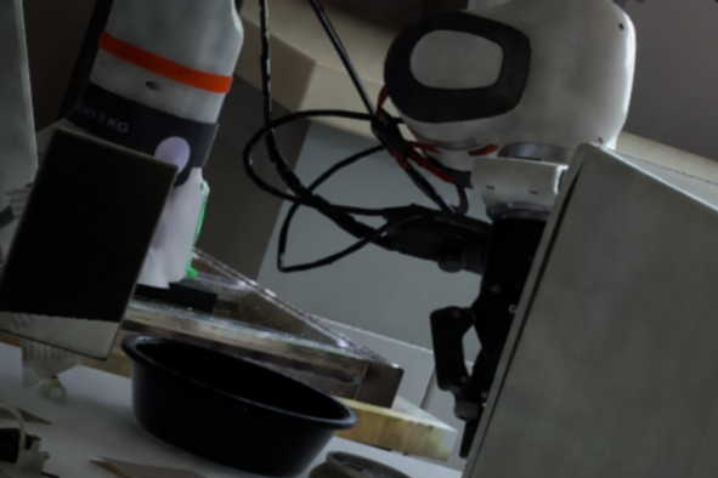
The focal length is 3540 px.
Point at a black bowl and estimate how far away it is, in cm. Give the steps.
Location: (192, 398)
Edges: (131, 378), (327, 443)
Size in the image = √((327 − 131)² + (443 − 378)²) = 206 px
Actual size ≈ 15.0 cm
Depth = focal length × actual size / size in the image = 3540 × 15.0 / 206 = 257.8 cm
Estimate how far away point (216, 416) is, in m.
2.514
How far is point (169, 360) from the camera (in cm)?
264.1
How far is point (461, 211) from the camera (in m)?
2.738
